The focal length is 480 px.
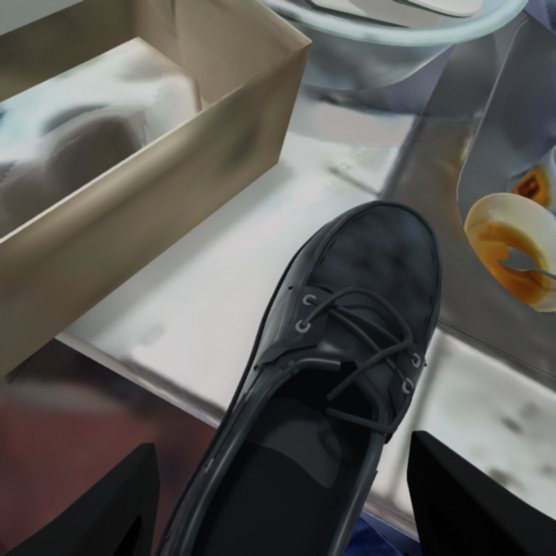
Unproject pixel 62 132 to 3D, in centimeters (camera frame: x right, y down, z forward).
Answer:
(-11.8, -7.9, 26.5)

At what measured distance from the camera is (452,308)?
333 mm

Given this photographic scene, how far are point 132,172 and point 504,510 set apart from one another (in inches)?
7.72

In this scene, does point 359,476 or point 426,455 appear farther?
point 359,476

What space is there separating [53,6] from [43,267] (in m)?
0.187

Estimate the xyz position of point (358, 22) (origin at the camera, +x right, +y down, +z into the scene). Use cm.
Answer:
(5.1, -16.3, 30.8)

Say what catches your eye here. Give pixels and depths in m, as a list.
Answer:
- metal spoon (522, 258): 0.553 m
- black shoe (334, 383): 0.273 m

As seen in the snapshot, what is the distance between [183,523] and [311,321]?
9.8cm

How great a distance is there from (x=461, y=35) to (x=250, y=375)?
0.262 metres

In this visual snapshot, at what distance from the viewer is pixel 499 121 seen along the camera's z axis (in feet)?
2.131

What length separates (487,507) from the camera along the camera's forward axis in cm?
7.2

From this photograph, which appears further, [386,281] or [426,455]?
[386,281]

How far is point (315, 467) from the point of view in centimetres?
25.0

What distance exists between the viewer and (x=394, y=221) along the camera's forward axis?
0.303m

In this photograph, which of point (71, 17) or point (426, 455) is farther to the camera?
point (71, 17)

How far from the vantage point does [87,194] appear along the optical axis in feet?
0.669

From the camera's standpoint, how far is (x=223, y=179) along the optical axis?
0.990 ft

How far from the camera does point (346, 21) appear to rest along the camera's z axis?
12.05 inches
